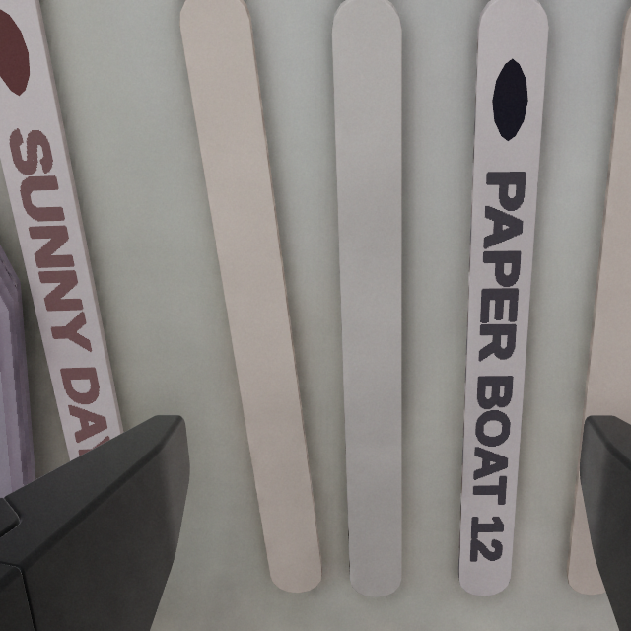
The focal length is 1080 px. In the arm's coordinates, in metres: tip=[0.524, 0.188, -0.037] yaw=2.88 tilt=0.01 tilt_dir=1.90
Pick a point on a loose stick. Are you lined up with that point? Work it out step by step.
Loose stick: at (76, 312)
Where the gripper would land: (383, 331)
Gap right in the picture ~ -0.049 m
Gap up in the picture ~ 0.005 m
Picture right, in the arm's axes = (cos(yaw), sin(yaw)) = (cos(2.88), sin(2.88)) = (-0.966, 0.259)
Picture up, in the arm's axes = (-sin(yaw), cos(yaw)) = (-0.259, -0.966)
Move = gap right * picture right + gap up * picture up = -0.049 * (-0.966, 0.259) + 0.005 * (-0.259, -0.966) = (0.046, -0.018) m
Goal = tip + move = (0.524, 0.188) + (0.046, -0.018) = (0.570, 0.170) m
Length of the move = sqrt(0.046**2 + (-0.018)**2) = 0.049 m
Lined up (within 0.02 m)? 0.049 >= 0.02, so no
